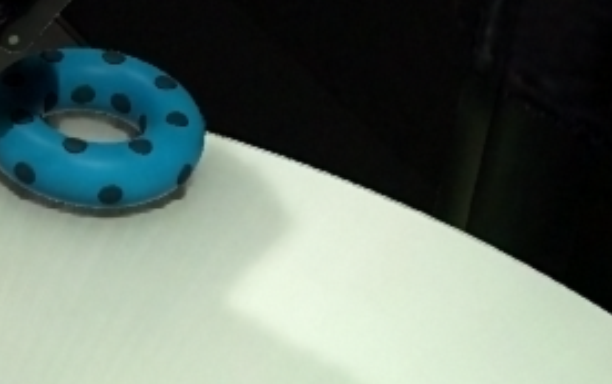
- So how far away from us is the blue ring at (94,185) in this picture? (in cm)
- 105.7 centimetres
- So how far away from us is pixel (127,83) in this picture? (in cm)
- 111.2 centimetres
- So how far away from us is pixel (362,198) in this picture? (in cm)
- 111.5 centimetres
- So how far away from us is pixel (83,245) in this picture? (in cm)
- 105.3 centimetres
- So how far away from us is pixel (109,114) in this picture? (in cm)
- 112.4 centimetres
